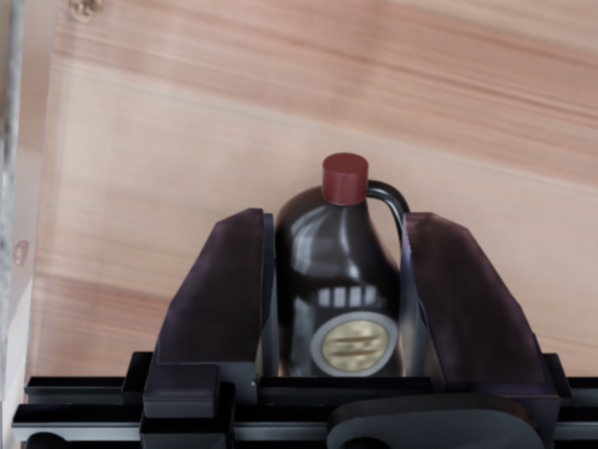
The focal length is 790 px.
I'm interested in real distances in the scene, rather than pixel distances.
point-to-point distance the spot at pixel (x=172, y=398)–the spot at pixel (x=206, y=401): 0.5 centimetres
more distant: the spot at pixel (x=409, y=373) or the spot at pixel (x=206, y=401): The spot at pixel (x=409, y=373)
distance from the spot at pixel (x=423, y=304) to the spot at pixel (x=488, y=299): 1.1 centimetres
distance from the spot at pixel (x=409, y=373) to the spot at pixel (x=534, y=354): 3.0 centimetres
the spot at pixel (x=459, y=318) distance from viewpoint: 12.4 centimetres
